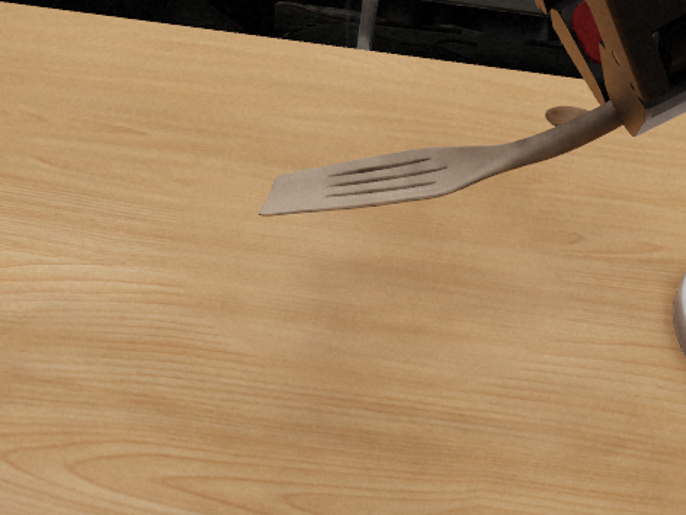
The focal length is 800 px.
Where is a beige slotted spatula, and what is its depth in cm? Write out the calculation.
Location: (311, 191)
Edge pixels: (261, 207), (619, 127)
Apparent span = sqrt((619 - 261)^2 + (207 - 127)^2) = 367 px
Real span ≈ 15.3 cm
Distance = focal length * real span / apparent span = 800 * 15.3 / 367 = 33.4 cm
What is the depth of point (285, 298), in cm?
42.5
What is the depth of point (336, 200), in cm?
33.0
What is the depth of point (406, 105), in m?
0.624
